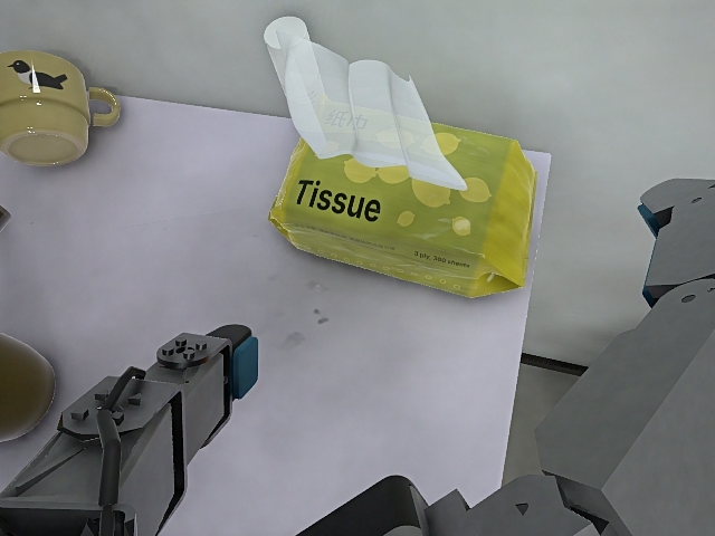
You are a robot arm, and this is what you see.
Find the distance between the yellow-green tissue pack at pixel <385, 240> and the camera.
Roughly 35.5 cm from the viewpoint.
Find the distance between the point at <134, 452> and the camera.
Roughly 12.6 cm from the viewpoint.
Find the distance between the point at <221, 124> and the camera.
Roughly 49.4 cm from the viewpoint.
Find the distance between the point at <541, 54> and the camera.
Roughly 35.1 cm from the viewpoint.
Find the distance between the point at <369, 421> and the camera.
Roughly 36.6 cm from the viewpoint.
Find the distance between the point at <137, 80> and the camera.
Roughly 50.7 cm from the viewpoint.
